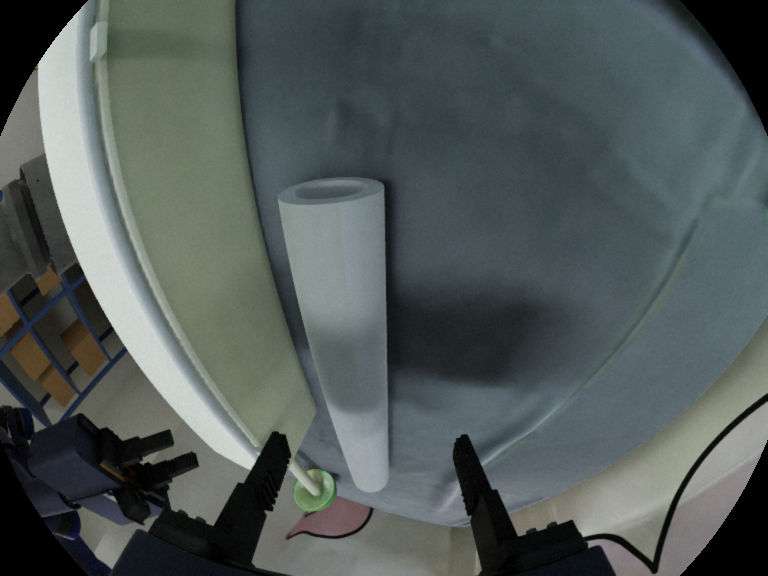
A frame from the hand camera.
Does the TCP fall short of point (x=142, y=471) after 10 millimeters along its heading? Write 1 for yes and 0 for no.
Answer: 1
Compute the left/right, up/down and forward/back components of the move to point (x=665, y=425), in the hand frame. Report lengths in millimeters.
Answer: Right by 255 millimeters / down by 47 millimeters / forward by 7 millimeters.
How far forward along the tool axis does the plastic wrap roll near (x=352, y=367) sit relative to the gripper's fingertips, in millimeters?
Answer: 15 millimeters.
In the tool frame, what is the left/right and up/down move toward the plastic wrap roll near (x=352, y=367), in millimeters?
Answer: Left by 7 millimeters / up by 39 millimeters.
Is point (x=257, y=12) left or right of the gripper, and by how much, in millimeters?
Answer: Left by 51 millimeters.
Left or right of the gripper: point (x=142, y=471)?
Answer: Left.
Along the approach axis only, how far from the fingertips to point (x=257, y=12), in millimeters?
Answer: 9 millimeters.
